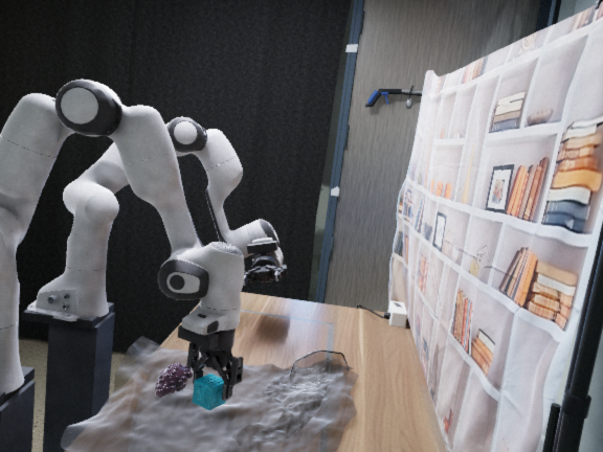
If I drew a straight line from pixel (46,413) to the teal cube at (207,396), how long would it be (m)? 0.75 meters
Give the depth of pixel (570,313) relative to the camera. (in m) 0.80 meters
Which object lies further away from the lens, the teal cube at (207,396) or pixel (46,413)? pixel (46,413)
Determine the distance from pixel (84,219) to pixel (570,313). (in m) 1.27 meters
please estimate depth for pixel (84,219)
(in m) 1.61 meters
